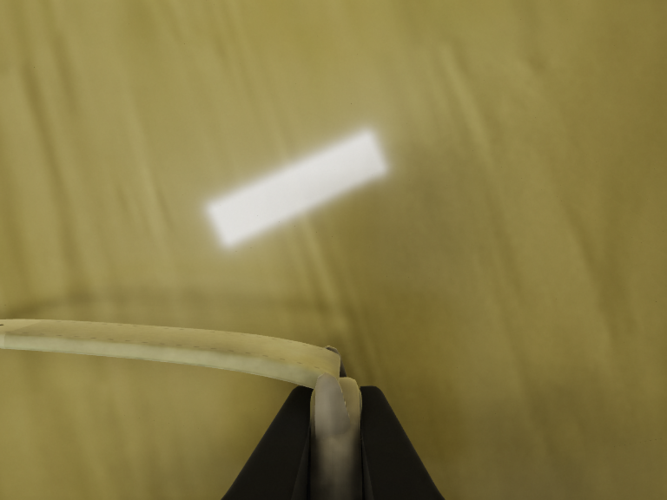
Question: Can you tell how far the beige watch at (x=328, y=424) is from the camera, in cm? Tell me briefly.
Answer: From the lens, the beige watch at (x=328, y=424) is about 9.0 cm away.

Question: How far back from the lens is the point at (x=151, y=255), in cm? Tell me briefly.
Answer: The distance from the camera to the point at (x=151, y=255) is 15.0 cm.

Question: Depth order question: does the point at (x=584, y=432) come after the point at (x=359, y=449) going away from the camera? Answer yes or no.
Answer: yes

